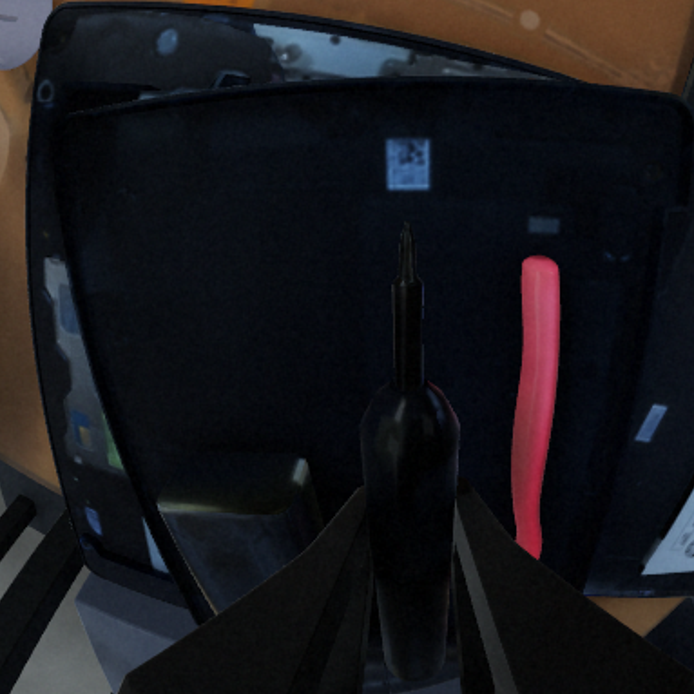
Compare the depth of the black precision screwdriver at (408, 555) and the pink cleaning brush at (535, 372); which is closer to the camera? Answer in JSON.
=> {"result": "black precision screwdriver"}
Compare the depth of pixel (60, 645) and pixel (415, 232); which is closer to the camera? Answer in JSON.
=> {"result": "pixel (415, 232)"}
Compare the depth of the translucent plastic bottle at (9, 2) and pixel (466, 598); which is closer to the camera? Answer in JSON.
=> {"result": "pixel (466, 598)"}
Compare the depth of pixel (281, 73) and pixel (33, 227); which is closer to the camera? Answer in JSON.
=> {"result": "pixel (281, 73)"}
Compare the depth of pixel (401, 386) and pixel (417, 169); which is closer to the camera? Answer in JSON.
=> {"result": "pixel (401, 386)"}
